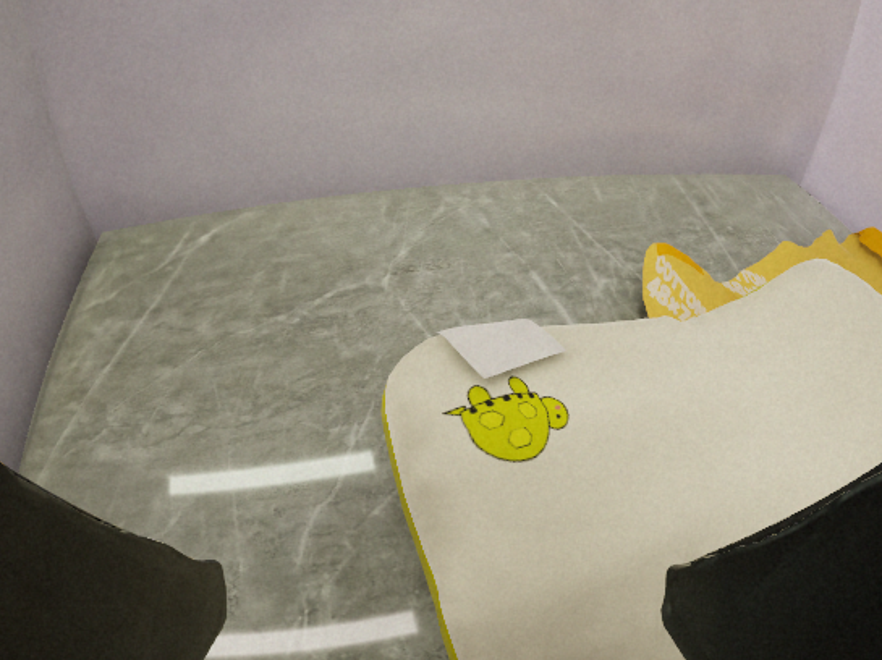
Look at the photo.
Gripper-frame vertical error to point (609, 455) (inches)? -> Down: 1.1 in
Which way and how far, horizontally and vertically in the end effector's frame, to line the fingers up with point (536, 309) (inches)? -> Right: 3.6 in, up: 1.1 in
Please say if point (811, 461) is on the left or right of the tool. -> Right
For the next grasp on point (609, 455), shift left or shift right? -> Right
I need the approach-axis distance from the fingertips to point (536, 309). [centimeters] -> 33.5 cm
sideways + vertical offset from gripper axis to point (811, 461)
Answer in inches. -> Right: 7.7 in, down: 1.6 in
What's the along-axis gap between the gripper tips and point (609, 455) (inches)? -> 4.8 in
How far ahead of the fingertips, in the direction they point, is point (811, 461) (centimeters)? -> 10.5 cm
